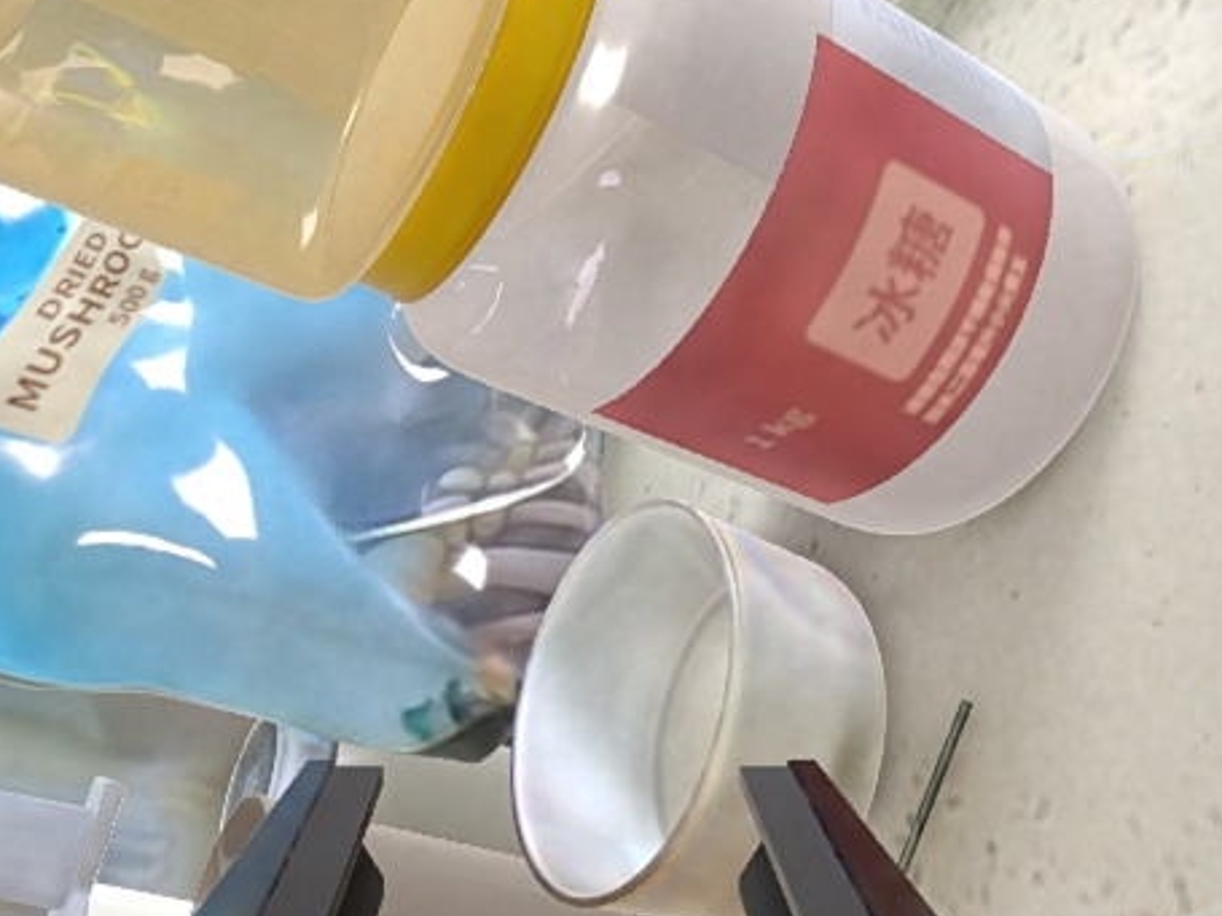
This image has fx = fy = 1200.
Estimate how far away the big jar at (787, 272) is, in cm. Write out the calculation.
Physical size: about 12.5 cm
Opposite edges: (695, 466), (911, 16)
Apparent size = sqrt((911 - 695)^2 + (466 - 16)^2) = 499 px
Depth = focal length * physical size / apparent size = 1200 * 12.5 / 499 = 30.1 cm
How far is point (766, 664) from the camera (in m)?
0.321
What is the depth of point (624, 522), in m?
0.399
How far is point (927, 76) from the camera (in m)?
0.291
